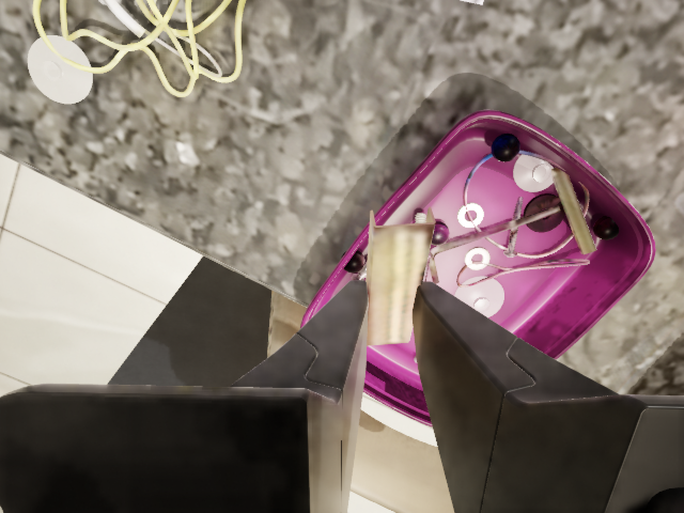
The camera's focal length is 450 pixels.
Q: in the gripper's own frame, how should the end effector translate to align with the white disc located at (43, 64)? In m, please.
=> left: 0.158 m, up: 0.051 m
In the approach direction, what's the distance between the fingertips and the white disc located at (43, 64)? In m, please.
=> 0.136 m
